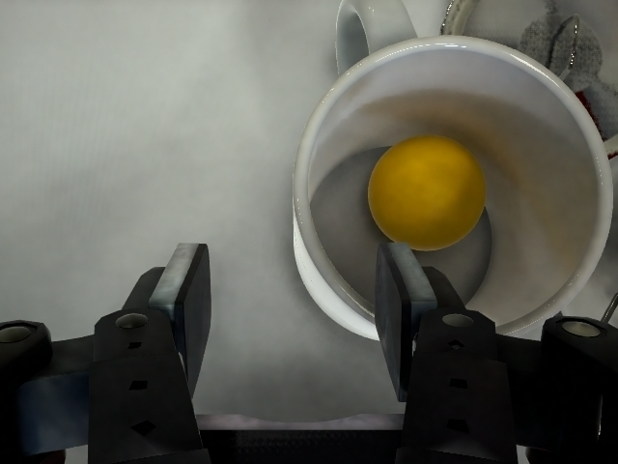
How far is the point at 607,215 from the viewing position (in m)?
0.168

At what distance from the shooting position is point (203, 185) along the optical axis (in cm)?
26.6

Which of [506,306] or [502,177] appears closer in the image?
[506,306]

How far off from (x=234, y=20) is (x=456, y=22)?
0.093m

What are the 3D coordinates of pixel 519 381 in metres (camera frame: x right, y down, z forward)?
(0.033, 0.024, 0.105)

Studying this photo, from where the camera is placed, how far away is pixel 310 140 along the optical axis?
0.169 metres

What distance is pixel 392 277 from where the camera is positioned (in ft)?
0.430

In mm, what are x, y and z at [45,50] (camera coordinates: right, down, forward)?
(-111, -77, 273)

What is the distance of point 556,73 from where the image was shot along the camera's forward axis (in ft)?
0.893

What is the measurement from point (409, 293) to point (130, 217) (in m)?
0.169

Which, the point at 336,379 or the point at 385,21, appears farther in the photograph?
the point at 336,379

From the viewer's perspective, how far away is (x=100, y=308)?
0.843 ft

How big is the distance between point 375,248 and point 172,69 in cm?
11.3

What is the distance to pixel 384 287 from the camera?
5.54 inches

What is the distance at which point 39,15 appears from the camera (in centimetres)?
27.6

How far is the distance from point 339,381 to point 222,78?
133mm

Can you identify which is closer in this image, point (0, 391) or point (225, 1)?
point (0, 391)
